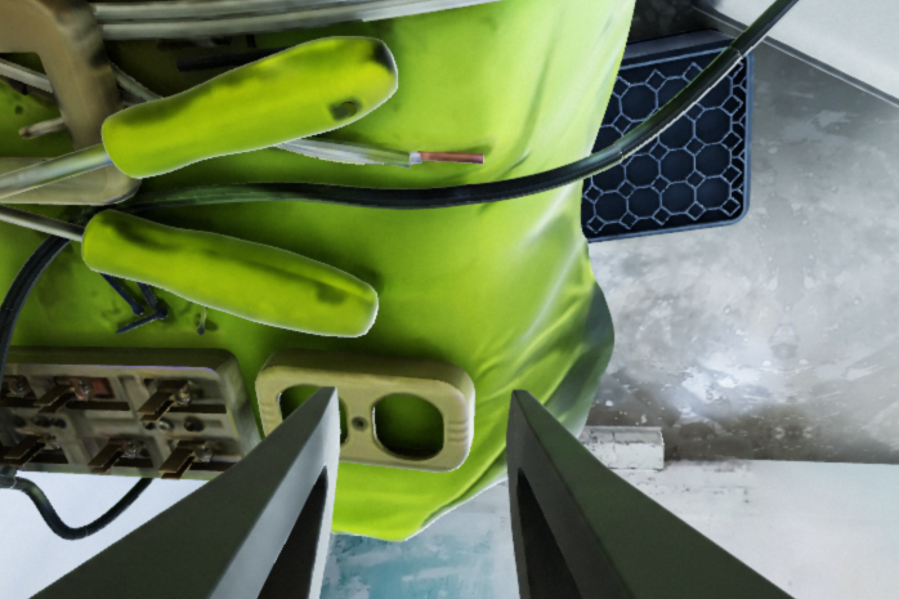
**How far ahead of the fingertips is the wire offcut @ (401, 161), measured along the gripper's pointing direction (centimetres)?**
Estimated 9.7 cm.

**Right or left: which way to slide the gripper toward the cream double socket cover plate @ (374, 384)?**
The answer is left.

**Along the approach vector, what's the offset from the TCP to the cream double socket cover plate @ (374, 384) (centimetres)?**
8.6 cm more.

